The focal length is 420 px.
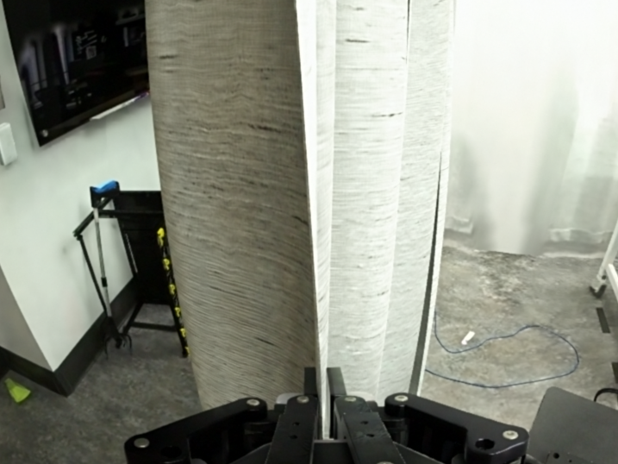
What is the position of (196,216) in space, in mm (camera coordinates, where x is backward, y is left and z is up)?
(-252, 69, 9)

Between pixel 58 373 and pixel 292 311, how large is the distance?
5.366 ft

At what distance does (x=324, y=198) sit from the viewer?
0.542ft

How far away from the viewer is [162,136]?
0.236 metres

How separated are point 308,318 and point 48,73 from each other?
4.685 ft

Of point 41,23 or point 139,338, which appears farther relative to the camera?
point 139,338

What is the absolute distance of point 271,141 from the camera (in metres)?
0.210

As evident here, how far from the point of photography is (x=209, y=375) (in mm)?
332

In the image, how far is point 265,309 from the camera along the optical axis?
26.6cm

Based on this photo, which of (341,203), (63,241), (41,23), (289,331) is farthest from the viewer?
(63,241)

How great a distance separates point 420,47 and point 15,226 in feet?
4.497

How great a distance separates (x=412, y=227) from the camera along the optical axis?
49.4 centimetres

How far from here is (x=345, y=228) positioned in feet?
1.062

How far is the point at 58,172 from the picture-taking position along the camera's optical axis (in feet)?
4.475

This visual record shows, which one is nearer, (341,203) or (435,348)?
(341,203)

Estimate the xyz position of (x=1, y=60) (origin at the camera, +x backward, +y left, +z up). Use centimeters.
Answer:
(-98.9, 96.7, 51.1)

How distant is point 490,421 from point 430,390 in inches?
64.15

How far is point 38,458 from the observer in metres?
1.206

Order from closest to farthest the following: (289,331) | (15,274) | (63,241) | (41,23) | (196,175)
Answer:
(196,175), (289,331), (41,23), (15,274), (63,241)

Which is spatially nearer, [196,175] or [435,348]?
[196,175]

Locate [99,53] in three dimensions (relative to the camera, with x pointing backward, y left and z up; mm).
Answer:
(-1426, 841, 698)

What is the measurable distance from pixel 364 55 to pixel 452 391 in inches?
63.49

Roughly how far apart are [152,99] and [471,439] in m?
0.236
